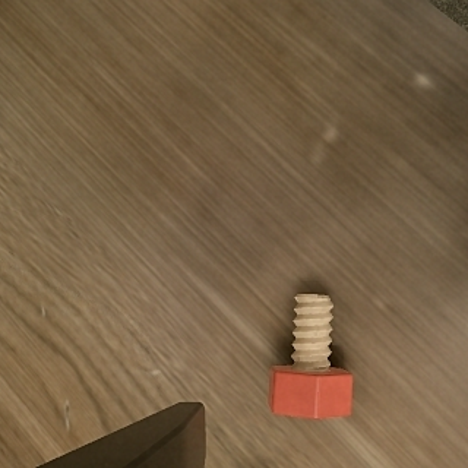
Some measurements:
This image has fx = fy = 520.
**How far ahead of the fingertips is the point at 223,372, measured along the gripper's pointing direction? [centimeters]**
Approx. 9.6 centimeters.

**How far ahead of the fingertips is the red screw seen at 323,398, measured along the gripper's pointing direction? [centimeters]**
Approx. 5.9 centimeters.

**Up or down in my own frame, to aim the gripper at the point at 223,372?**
It's down in the gripper's frame.

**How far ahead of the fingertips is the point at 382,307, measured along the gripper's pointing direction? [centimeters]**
Approx. 7.6 centimeters.

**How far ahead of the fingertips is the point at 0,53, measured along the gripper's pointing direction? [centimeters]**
Approx. 13.1 centimeters.

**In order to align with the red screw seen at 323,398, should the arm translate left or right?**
Looks like left.

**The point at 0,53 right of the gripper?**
Nope.

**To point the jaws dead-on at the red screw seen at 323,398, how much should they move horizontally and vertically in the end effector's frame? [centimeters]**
You'd move 1.3 centimeters left and 1.9 centimeters down.

